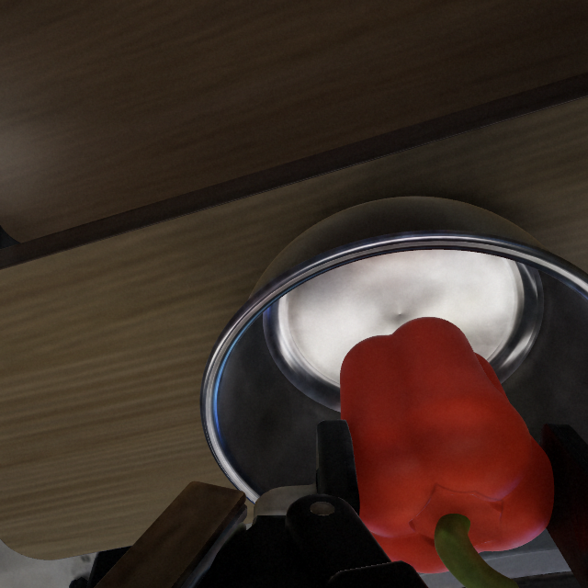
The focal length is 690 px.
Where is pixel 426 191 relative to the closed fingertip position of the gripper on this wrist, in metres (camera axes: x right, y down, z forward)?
(0.004, -0.069, 0.038)

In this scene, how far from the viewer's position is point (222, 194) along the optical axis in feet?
0.696

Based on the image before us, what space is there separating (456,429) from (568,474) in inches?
1.02

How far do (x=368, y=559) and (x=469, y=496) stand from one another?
0.159 feet

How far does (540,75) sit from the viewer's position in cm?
31.2

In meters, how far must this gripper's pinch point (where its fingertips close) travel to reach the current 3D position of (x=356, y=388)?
0.025

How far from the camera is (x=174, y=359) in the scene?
0.245m

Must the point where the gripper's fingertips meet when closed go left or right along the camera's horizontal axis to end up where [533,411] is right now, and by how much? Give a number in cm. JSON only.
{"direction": "right", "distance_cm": 4.4}

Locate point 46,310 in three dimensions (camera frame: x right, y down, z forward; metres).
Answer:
(-0.083, 0.005, 0.233)

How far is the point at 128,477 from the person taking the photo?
283 millimetres

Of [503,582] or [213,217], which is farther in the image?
[213,217]

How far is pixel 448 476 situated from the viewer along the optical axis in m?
0.142

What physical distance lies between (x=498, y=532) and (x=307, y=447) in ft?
0.313

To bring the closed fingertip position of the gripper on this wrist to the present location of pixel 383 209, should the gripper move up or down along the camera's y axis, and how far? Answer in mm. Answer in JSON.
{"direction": "up", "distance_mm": 61}

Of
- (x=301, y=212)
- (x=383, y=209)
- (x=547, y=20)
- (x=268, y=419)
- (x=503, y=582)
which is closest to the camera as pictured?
(x=503, y=582)

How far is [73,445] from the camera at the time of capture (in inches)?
10.72

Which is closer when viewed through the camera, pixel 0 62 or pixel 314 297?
pixel 314 297

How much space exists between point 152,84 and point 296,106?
6.7cm

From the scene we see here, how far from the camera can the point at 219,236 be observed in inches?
8.45

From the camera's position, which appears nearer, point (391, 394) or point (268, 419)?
point (391, 394)

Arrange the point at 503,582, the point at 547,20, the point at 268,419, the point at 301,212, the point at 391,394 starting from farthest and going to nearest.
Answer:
the point at 547,20 → the point at 268,419 → the point at 301,212 → the point at 391,394 → the point at 503,582

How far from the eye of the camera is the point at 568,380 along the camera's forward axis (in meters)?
0.216

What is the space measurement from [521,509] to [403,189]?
96 millimetres

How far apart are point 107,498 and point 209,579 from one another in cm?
20.5

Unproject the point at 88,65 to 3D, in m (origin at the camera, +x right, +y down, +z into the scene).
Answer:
(-0.094, -0.104, 0.317)

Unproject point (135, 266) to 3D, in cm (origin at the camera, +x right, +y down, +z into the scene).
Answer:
(-5.1, -0.9, 22.2)

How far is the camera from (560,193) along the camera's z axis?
0.203 meters
